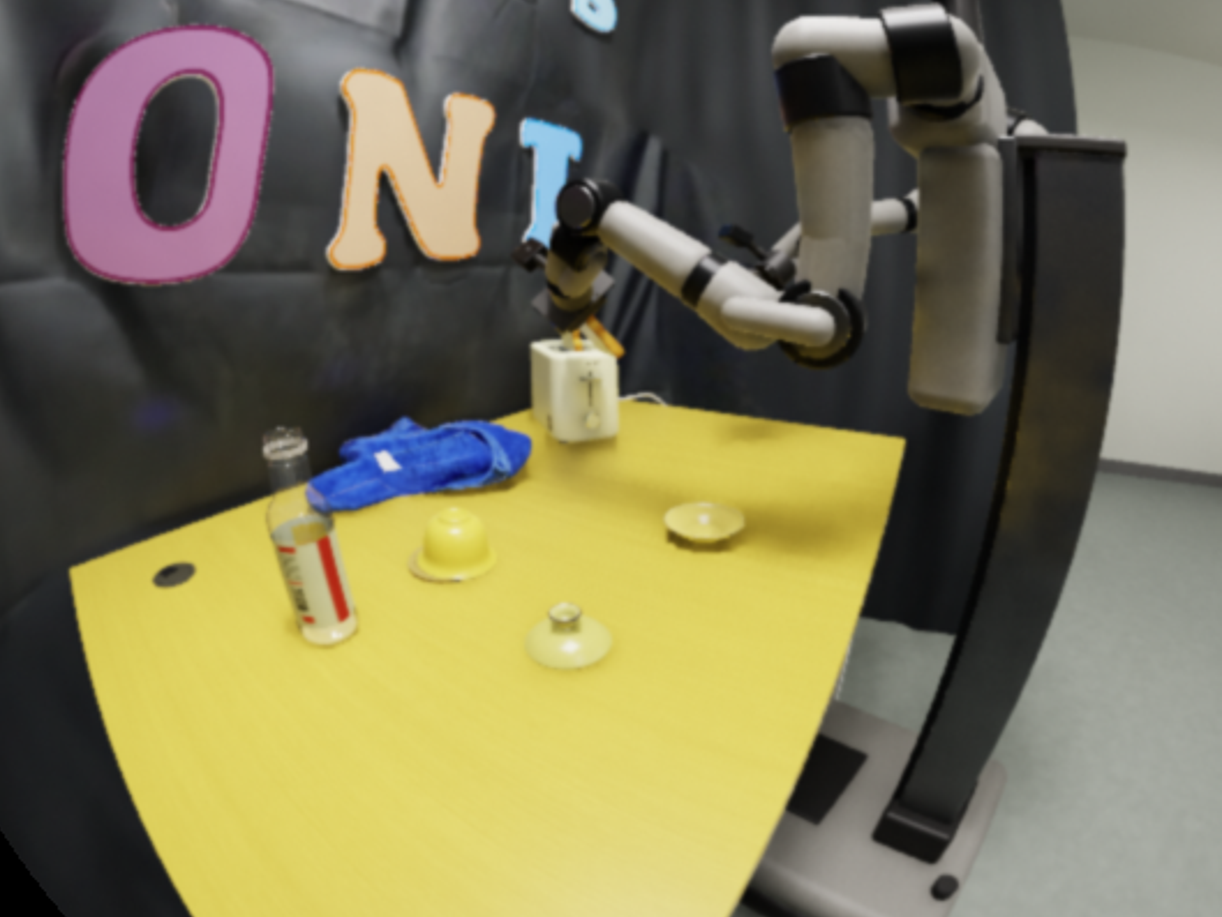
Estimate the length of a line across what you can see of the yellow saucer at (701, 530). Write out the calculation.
Real size: about 9.3 cm
Edges: (665, 523), (743, 523)
Apparent size = 743 - 665 = 78 px
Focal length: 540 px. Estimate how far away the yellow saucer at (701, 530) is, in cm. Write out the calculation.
Distance from the camera = focal length * real size / apparent size = 540 * 9.3 / 78 = 64.4 cm
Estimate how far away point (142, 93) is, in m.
0.33
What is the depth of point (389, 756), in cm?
28.5
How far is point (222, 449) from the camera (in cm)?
58.7
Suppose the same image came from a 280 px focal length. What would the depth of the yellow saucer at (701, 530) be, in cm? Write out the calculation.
Distance from the camera = focal length * real size / apparent size = 280 * 9.3 / 78 = 33.4 cm
